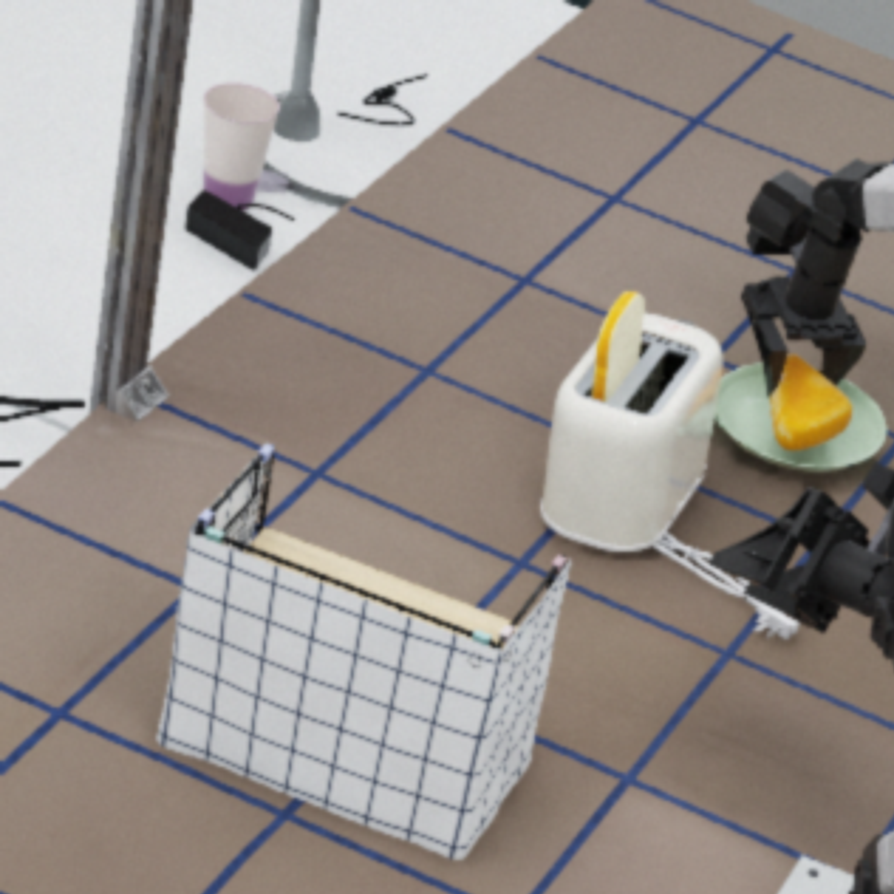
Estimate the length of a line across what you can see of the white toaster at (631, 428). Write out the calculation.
Actual size: about 26.4 cm
Edge pixels: (610, 551), (651, 314)
Size in pixels = sqrt((651 - 610)^2 + (551 - 314)^2) = 241 px
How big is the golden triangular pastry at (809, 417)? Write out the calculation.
Actual size: about 8.3 cm
Edge pixels: (776, 387), (833, 438)
Size in pixels = sqrt((833 - 776)^2 + (438 - 387)^2) = 76 px
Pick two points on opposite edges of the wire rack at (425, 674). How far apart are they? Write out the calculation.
Actual size: about 35.4 cm
Edge pixels: (181, 583), (536, 718)
Size in pixels = sqrt((536 - 181)^2 + (718 - 583)^2) = 380 px
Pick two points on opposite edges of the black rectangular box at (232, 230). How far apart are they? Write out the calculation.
Actual size: about 11.1 cm
Edge pixels: (187, 203), (268, 252)
Size in pixels = sqrt((268 - 187)^2 + (252 - 203)^2) = 95 px
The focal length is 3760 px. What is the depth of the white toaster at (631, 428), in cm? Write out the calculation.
Depth = focal length * actual size / size in pixels = 3760 * 26.4 / 241 = 411.9 cm
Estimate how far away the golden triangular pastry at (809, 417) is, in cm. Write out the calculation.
Depth = focal length * actual size / size in pixels = 3760 * 8.3 / 76 = 410.6 cm
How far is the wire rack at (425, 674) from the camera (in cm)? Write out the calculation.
Depth = focal length * actual size / size in pixels = 3760 * 35.4 / 380 = 350.3 cm
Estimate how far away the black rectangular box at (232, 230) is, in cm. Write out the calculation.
Depth = focal length * actual size / size in pixels = 3760 * 11.1 / 95 = 439.3 cm
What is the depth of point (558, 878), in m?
3.465
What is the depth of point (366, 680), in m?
3.381
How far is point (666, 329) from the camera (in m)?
3.942
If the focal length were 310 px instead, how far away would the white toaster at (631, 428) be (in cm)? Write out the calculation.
Depth = focal length * actual size / size in pixels = 310 * 26.4 / 241 = 34.0 cm
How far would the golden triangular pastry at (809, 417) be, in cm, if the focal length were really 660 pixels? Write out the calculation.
Depth = focal length * actual size / size in pixels = 660 * 8.3 / 76 = 72.1 cm
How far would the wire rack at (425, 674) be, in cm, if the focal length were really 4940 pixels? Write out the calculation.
Depth = focal length * actual size / size in pixels = 4940 * 35.4 / 380 = 460.2 cm
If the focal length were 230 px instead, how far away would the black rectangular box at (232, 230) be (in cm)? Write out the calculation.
Depth = focal length * actual size / size in pixels = 230 * 11.1 / 95 = 26.9 cm
